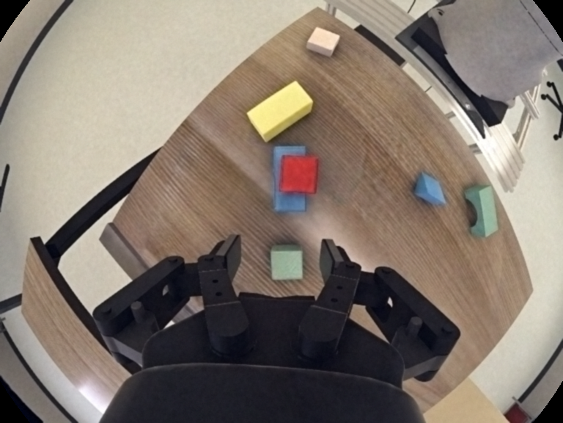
Find the distance between the cream block at pixel (x=320, y=42) and the camera. Use centimeters. Reply in plain English. The camera is separated from the cream block at pixel (x=320, y=42) by 20.6 centimeters.
Can you estimate how far the green cube at pixel (x=284, y=264) is from the red cube at pixel (x=303, y=175)? Use centimeters. Reply in plain English. In the real scene, the red cube at pixel (x=303, y=175) and the green cube at pixel (x=284, y=264) are separated by 8.8 centimeters, point to point.
the depth at the spot at pixel (x=310, y=304)? Use centimeters. Reply in plain English. The camera is separated from the spot at pixel (x=310, y=304) by 8.1 centimeters.
